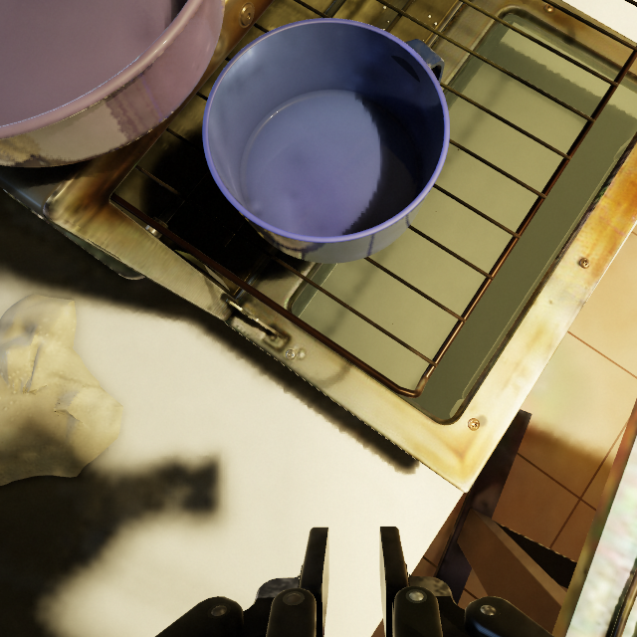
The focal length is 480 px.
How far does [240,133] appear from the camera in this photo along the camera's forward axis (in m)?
0.246

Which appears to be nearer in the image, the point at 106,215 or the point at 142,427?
the point at 106,215

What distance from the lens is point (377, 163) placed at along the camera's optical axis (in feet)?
0.816

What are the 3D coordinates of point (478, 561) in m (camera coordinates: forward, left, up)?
(0.887, -0.308, -0.462)

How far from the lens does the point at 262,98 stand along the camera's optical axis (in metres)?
0.245

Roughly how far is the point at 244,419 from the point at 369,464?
105mm

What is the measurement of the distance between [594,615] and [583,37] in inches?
21.15

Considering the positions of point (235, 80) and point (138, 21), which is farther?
point (235, 80)

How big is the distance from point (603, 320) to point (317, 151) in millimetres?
1282

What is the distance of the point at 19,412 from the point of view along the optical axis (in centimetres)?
38.6

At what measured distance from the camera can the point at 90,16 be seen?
0.153m

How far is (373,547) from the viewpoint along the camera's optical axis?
0.358m

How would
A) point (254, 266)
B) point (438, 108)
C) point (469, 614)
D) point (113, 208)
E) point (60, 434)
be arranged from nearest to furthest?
point (469, 614) → point (113, 208) → point (438, 108) → point (254, 266) → point (60, 434)

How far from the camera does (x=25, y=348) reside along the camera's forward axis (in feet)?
1.280

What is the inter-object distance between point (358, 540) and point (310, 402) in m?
0.110

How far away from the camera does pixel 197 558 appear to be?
0.372 m

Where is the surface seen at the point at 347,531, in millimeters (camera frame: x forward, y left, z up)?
(363, -25, -162)
